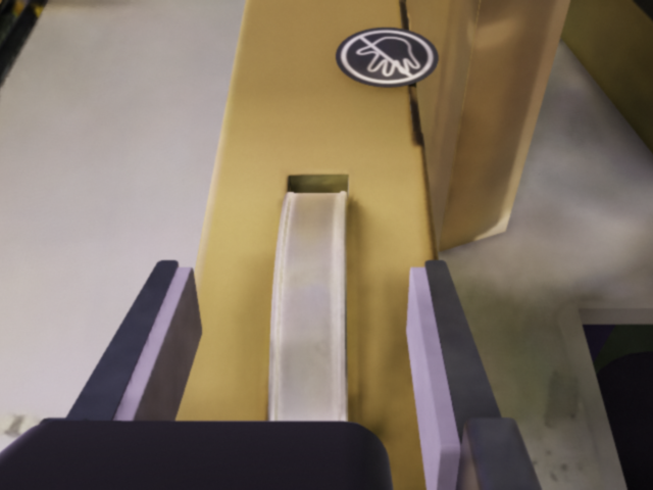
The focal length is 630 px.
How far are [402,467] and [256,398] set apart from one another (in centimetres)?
3.9

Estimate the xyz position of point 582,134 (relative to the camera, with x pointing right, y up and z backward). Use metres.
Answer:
(0.276, 0.119, -0.673)

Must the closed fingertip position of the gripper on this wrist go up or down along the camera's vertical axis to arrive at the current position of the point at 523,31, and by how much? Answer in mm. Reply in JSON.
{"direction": "up", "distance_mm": 153}

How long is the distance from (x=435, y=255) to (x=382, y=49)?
0.103 m

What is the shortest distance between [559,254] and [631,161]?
157 mm

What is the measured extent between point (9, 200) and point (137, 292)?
18.8cm

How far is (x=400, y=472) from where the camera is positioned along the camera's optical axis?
0.471 feet

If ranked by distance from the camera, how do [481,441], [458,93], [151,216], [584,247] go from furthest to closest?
[151,216] → [584,247] → [458,93] → [481,441]

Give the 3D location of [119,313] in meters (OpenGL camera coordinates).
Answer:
(-0.177, -0.059, -0.547)

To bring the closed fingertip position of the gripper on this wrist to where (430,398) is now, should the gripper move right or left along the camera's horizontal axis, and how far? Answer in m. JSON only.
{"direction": "right", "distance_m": 0.021}

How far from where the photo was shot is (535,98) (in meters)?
0.467

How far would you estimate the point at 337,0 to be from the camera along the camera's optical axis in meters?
0.274

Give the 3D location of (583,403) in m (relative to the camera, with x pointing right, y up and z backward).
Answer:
(0.197, -0.122, -0.478)

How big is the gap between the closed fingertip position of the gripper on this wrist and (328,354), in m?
0.018

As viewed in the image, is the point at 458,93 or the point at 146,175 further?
the point at 146,175

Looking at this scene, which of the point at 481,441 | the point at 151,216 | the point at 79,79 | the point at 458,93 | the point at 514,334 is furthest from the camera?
the point at 79,79

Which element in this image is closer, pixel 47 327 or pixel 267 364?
pixel 267 364

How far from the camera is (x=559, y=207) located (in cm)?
60.6

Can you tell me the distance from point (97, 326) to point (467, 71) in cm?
36.2

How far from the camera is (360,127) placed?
0.220m

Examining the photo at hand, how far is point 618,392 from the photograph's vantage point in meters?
0.833

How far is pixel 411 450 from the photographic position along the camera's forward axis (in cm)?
14.7

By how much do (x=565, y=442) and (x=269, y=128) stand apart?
360mm

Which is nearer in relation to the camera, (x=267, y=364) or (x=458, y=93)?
(x=267, y=364)

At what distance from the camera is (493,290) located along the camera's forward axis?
54.8 cm

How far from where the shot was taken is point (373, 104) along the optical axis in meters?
0.228

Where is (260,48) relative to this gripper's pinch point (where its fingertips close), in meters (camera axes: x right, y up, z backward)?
(-0.021, 0.090, -0.118)
